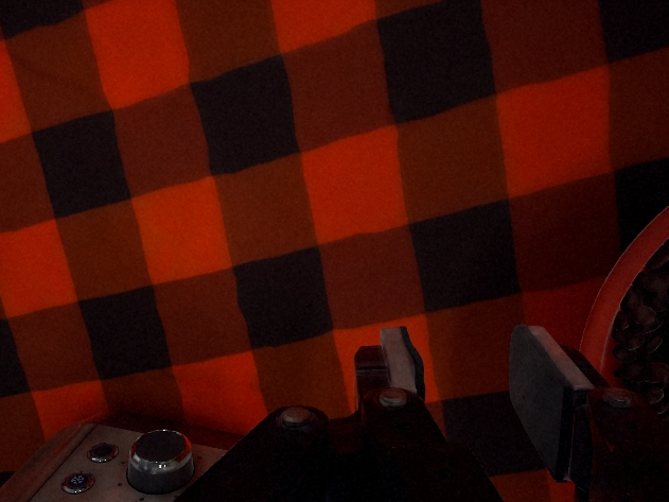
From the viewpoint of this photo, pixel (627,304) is 236 millimetres away.
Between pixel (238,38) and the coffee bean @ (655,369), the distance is 205 millimetres.
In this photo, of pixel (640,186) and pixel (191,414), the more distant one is pixel (191,414).
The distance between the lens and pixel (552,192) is 257 millimetres.
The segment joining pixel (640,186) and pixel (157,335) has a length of 218 millimetres.
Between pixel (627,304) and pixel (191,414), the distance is 200 millimetres.
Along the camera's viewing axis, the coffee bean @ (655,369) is 236 millimetres out.
